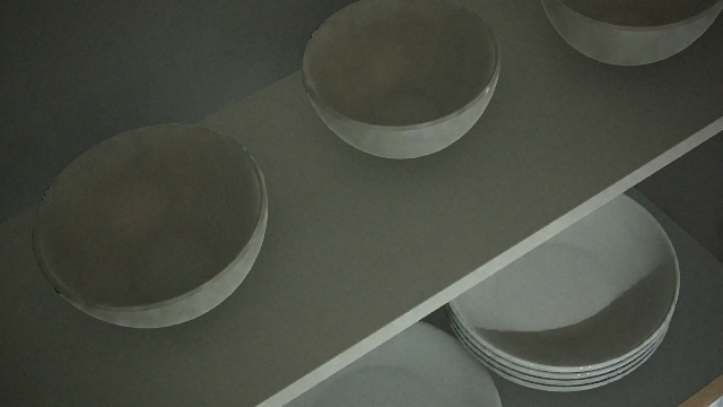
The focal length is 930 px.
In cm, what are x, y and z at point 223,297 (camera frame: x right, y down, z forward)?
(-7.7, 5.3, 52.0)

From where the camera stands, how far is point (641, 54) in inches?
23.87

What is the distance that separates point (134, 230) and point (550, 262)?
1.432ft

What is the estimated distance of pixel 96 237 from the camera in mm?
575

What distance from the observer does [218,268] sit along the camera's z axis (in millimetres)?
570

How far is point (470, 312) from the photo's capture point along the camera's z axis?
0.84 metres

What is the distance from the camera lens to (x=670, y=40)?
59.3 cm

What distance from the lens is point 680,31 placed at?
1.928 ft

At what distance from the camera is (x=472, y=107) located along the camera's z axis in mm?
560

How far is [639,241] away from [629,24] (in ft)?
0.85

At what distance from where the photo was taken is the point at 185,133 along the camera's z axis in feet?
1.88

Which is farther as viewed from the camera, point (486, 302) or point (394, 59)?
point (486, 302)

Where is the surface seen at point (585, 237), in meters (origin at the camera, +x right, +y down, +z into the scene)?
(0.214, 0.033, 0.890)

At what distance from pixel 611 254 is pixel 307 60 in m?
0.41

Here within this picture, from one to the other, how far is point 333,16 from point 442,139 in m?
0.12

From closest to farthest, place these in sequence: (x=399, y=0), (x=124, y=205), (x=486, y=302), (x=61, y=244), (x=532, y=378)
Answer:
(x=61, y=244) → (x=124, y=205) → (x=399, y=0) → (x=532, y=378) → (x=486, y=302)

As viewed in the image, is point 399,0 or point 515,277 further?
point 515,277

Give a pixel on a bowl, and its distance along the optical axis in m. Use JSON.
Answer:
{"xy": [102, 231], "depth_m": 0.579}
